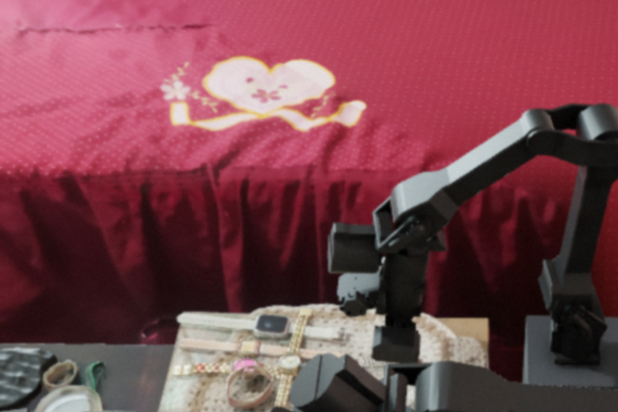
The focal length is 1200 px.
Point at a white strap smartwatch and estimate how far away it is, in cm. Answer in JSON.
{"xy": [272, 322], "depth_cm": 175.5}
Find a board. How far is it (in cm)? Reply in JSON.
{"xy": [168, 402], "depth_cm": 166.6}
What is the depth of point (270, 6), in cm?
225.6
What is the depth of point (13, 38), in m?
2.212
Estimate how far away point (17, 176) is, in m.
1.883
